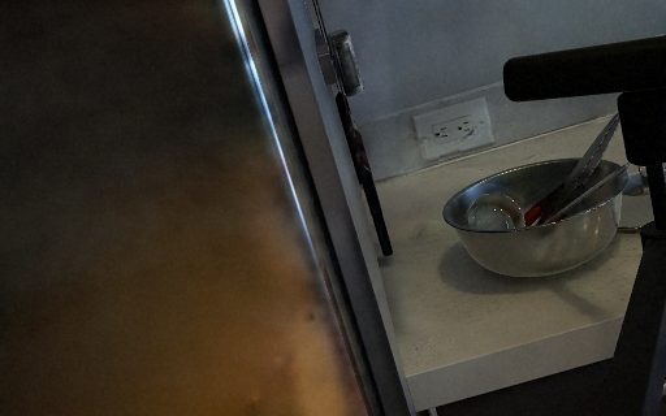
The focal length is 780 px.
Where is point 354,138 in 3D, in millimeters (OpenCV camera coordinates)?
(26, -83, 932)

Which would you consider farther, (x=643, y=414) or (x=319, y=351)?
(x=319, y=351)

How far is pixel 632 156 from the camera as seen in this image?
1.561 feet

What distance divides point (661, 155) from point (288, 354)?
252 millimetres

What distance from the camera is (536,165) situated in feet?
2.993

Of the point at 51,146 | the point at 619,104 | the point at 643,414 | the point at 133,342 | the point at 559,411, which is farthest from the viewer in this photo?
the point at 559,411

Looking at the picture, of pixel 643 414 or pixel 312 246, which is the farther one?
pixel 312 246

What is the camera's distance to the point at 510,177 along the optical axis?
919 millimetres

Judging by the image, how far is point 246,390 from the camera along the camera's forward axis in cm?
44.6

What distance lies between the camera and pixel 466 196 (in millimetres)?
900

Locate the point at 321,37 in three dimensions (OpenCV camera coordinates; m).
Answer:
(-0.014, -0.222, 1.008)

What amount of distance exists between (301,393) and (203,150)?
154mm

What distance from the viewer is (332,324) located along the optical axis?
447 mm

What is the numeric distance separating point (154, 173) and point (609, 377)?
0.248 metres

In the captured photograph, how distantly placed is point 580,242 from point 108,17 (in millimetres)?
534

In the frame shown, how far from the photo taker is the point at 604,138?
2.860 feet

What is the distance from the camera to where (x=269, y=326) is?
43.9cm

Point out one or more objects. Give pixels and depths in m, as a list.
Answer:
- kitchen knife (375, 206): 0.921 m
